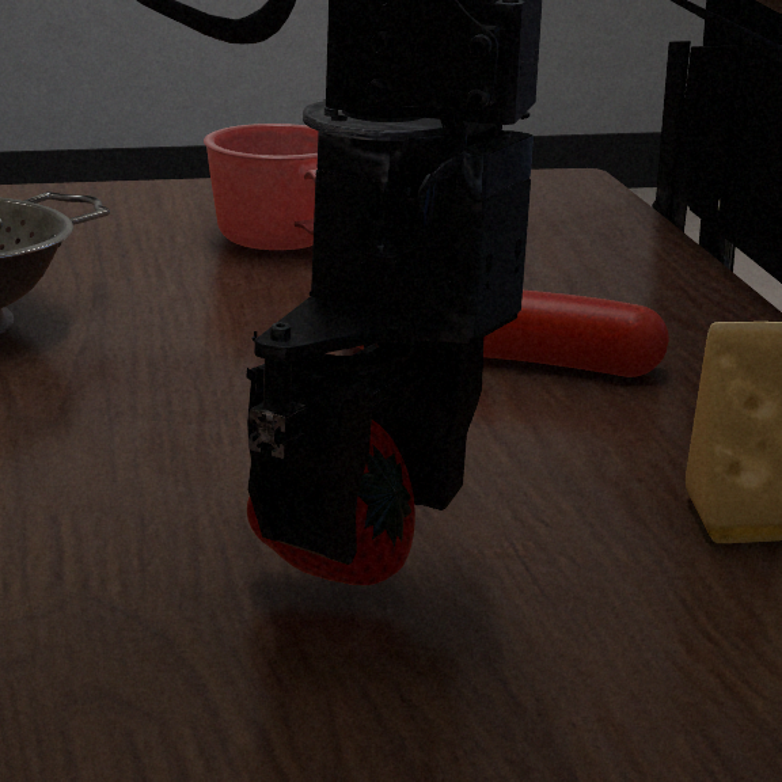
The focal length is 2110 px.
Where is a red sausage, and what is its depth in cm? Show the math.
Pixel: (550, 323)
Endpoints: (572, 367), (582, 296)
Size in the image = sqrt((582 - 572)**2 + (367 - 296)**2) = 72 px
True size ~ 2.5 cm
Distance from the camera = focal length * true size / size in the image = 2110 * 2.5 / 72 = 73.3 cm
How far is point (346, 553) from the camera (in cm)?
52.5
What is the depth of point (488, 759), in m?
0.483
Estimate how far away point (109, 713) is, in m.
0.501
